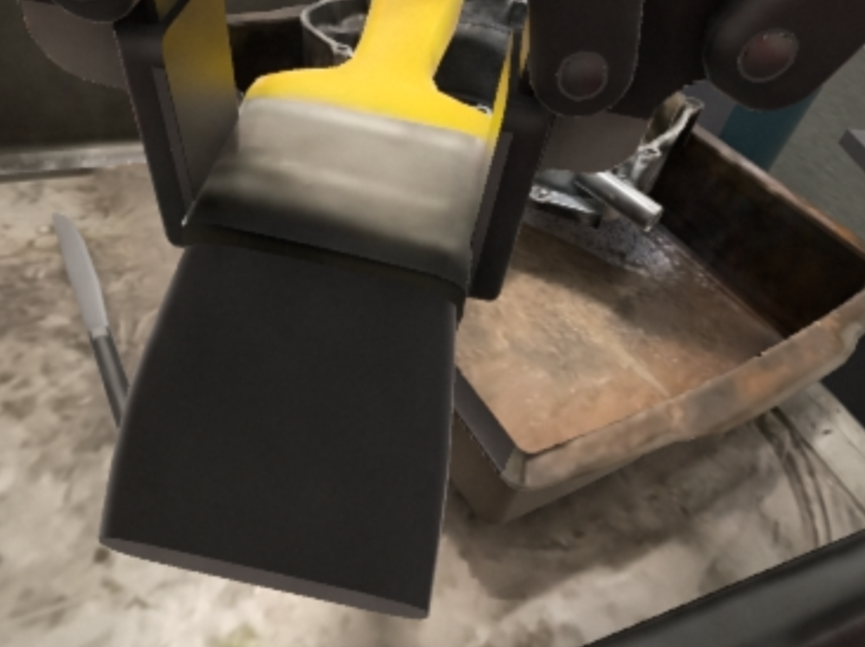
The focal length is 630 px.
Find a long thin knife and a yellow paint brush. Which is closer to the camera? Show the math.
Long thin knife: at (100, 343), depth ≈ 31.7 cm
Yellow paint brush: at (320, 456), depth ≈ 7.4 cm
Compare the depths: 7.4 < 31.7
Closer to the camera: yellow paint brush
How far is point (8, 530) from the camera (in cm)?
26.0
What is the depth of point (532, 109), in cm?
7.8
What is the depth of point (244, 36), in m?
0.43
